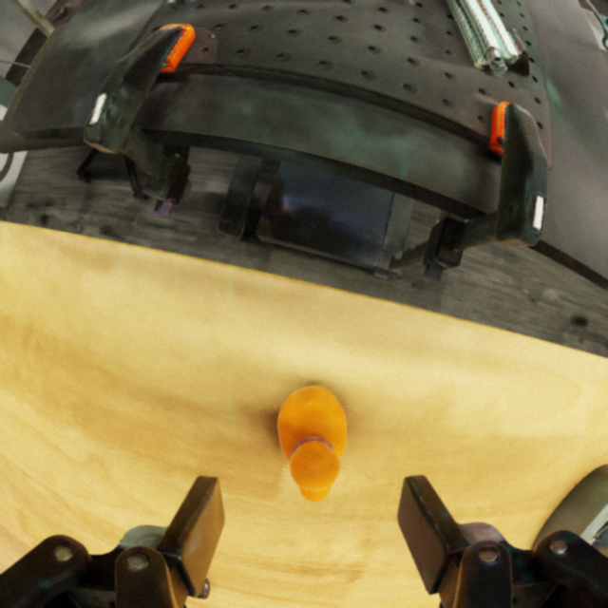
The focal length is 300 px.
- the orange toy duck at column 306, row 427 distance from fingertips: 1.9 inches
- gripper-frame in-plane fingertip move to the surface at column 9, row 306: 9.5 inches left, 2.4 inches up
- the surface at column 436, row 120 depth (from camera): 5.8 inches
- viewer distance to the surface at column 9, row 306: 6.4 inches
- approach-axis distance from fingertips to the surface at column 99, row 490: 2.8 inches
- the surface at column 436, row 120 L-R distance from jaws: 3.0 inches right
